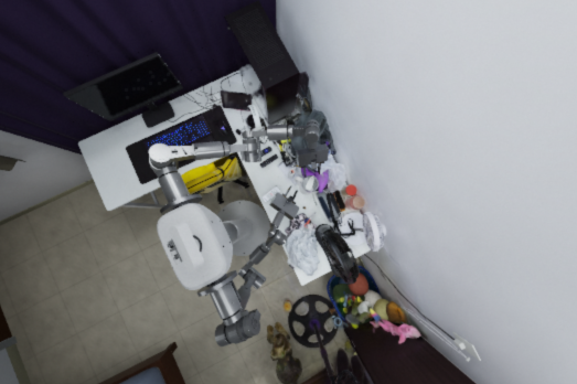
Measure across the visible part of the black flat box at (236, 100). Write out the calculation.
Physical span ~ 21.9 cm
Endpoints: (220, 99), (251, 102)
Span in the image = sqrt((251 - 220)**2 + (102 - 99)**2) = 31 px
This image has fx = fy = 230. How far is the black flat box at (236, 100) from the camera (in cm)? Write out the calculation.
Distance = focal length * physical span / span in the image = 230 * 21.9 / 31 = 162.5 cm
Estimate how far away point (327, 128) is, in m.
1.455
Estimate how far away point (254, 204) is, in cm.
208.4
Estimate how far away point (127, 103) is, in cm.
140.7
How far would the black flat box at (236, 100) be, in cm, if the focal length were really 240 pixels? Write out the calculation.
Distance = focal length * physical span / span in the image = 240 * 21.9 / 31 = 169.5 cm
